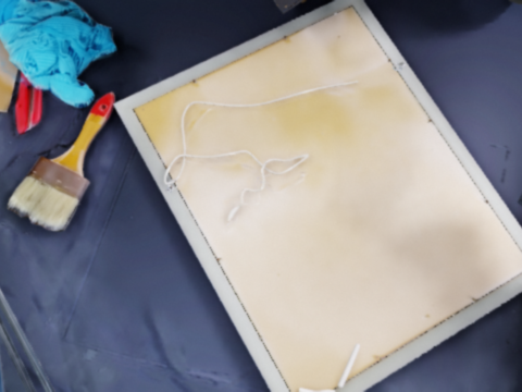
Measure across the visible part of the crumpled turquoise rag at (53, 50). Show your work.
Physical size ≈ 12.6 cm
Endpoints: (31, 83), (82, 9)
Apparent size = √((82 - 31)² + (83 - 9)²) = 90 px
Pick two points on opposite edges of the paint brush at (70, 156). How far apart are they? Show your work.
Physical size ≈ 20.1 cm
Endpoints: (32, 223), (107, 92)
Apparent size = √((107 - 32)² + (223 - 92)²) = 151 px
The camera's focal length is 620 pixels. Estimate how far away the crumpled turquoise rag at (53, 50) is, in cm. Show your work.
Distance from the camera = focal length × physical size / apparent size = 620 × 12.6 / 90 = 86.8 cm
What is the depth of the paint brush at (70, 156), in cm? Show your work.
Distance from the camera = focal length × physical size / apparent size = 620 × 20.1 / 151 = 82.5 cm
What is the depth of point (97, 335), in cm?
76.7
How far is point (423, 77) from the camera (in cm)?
90.3
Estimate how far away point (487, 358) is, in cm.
79.1
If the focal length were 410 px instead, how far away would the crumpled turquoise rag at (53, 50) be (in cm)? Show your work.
Distance from the camera = focal length × physical size / apparent size = 410 × 12.6 / 90 = 57.4 cm
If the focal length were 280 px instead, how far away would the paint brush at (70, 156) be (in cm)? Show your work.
Distance from the camera = focal length × physical size / apparent size = 280 × 20.1 / 151 = 37.3 cm
